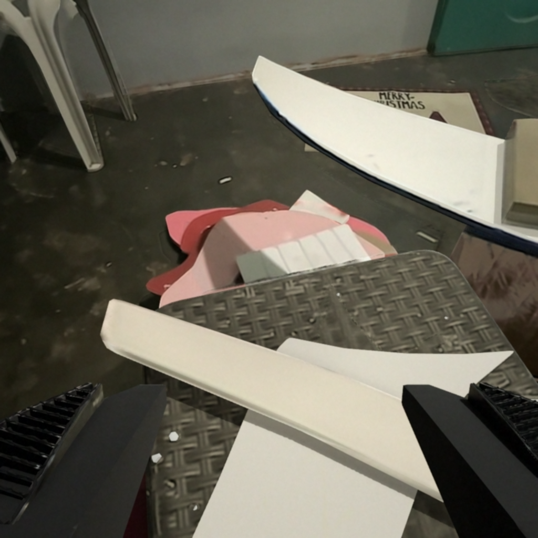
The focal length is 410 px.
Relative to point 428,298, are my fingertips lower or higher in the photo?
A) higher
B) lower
B)
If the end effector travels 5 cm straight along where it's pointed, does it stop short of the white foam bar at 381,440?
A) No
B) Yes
B)
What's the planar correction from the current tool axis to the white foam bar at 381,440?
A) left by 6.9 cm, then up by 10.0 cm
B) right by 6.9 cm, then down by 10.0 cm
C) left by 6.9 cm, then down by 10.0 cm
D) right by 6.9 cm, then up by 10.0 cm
B)
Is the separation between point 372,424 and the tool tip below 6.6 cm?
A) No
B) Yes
A)
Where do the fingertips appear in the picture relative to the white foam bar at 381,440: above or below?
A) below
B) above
B)
